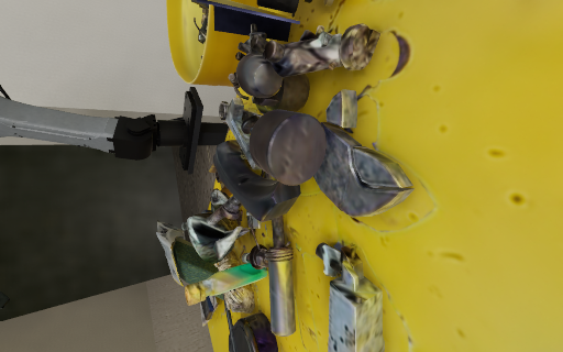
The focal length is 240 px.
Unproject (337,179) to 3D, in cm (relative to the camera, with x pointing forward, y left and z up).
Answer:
(17.3, -4.0, -0.3)

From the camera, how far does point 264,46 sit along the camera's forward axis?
0.17 meters

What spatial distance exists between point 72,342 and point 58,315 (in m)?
0.26

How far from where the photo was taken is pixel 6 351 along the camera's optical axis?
3.185 feet

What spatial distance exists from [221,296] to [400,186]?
1.406 feet

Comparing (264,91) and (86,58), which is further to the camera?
(86,58)

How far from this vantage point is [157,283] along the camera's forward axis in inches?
56.36

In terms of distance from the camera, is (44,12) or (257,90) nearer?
(257,90)

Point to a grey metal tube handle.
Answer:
[283, 328]

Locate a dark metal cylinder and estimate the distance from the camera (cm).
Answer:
(276, 133), 15.7 cm

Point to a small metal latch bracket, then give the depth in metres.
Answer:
[346, 331], 0.157 metres

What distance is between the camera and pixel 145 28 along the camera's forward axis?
3.001ft

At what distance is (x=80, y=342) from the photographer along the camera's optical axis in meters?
1.01

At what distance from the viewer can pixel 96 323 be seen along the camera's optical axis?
111.7 centimetres

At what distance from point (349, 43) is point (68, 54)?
982 mm

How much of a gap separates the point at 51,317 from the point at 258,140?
1637mm

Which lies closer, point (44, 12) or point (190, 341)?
point (44, 12)

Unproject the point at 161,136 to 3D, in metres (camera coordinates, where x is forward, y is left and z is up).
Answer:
(0.534, 0.270, 0.087)

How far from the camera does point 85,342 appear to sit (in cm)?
101.5

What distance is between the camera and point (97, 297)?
130.0 centimetres
